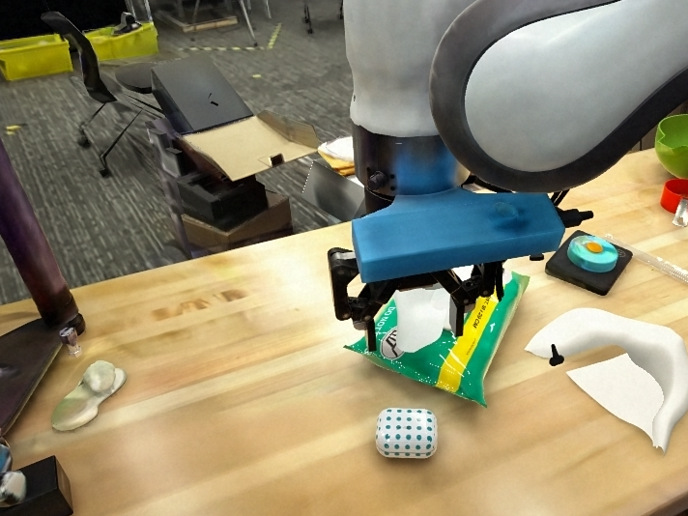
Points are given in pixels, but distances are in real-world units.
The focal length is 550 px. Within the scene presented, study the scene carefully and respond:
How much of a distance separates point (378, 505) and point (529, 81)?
0.421 m

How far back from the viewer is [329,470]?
545mm

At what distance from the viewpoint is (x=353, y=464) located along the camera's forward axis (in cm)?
54.8

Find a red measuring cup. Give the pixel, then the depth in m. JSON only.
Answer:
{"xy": [683, 206], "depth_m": 0.840}

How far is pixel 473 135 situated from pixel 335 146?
1.977 metres

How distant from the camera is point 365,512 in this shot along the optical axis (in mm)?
506

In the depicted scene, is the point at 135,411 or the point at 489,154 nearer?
the point at 489,154

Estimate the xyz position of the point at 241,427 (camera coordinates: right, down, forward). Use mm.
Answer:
(-107, 179, 597)

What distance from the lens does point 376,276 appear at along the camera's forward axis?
34.2 centimetres

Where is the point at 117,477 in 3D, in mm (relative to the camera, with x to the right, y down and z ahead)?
(-218, 214, 561)

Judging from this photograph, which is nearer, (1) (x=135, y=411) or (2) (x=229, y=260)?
(1) (x=135, y=411)

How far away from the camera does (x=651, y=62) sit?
0.208 m

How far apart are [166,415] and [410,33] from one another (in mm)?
488

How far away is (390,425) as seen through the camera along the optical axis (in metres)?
0.543

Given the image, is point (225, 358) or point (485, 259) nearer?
point (485, 259)

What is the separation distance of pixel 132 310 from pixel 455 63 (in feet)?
2.133

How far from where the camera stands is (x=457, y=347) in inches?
23.60

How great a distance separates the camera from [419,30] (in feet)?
1.018

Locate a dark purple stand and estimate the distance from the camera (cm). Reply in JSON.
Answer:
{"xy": [7, 364], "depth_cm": 66.9}

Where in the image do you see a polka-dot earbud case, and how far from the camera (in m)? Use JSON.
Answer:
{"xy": [419, 427], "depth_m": 0.538}
